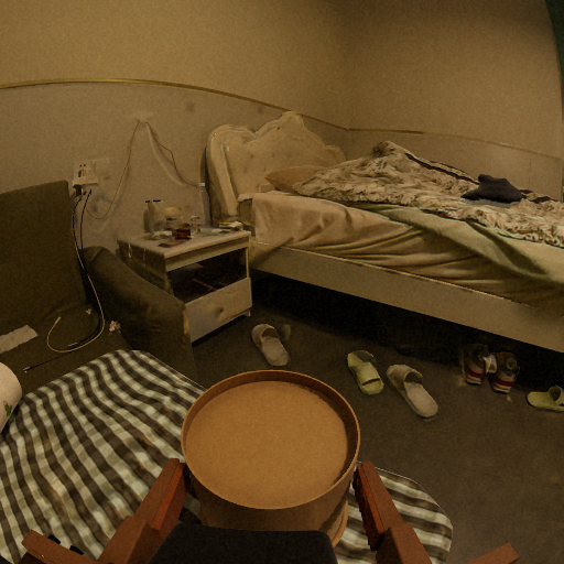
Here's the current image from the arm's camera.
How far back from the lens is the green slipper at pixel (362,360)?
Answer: 979 mm.
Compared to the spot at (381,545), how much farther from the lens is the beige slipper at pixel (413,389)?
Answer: 812 mm.
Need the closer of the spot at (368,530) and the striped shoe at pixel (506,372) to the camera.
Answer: The spot at (368,530).
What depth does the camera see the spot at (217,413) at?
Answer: 115 mm.
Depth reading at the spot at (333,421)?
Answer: 111 mm.
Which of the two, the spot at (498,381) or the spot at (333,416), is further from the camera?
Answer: The spot at (498,381).
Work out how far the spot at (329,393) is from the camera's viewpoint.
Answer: 123 mm.
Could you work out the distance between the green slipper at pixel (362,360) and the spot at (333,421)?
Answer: 938 mm.
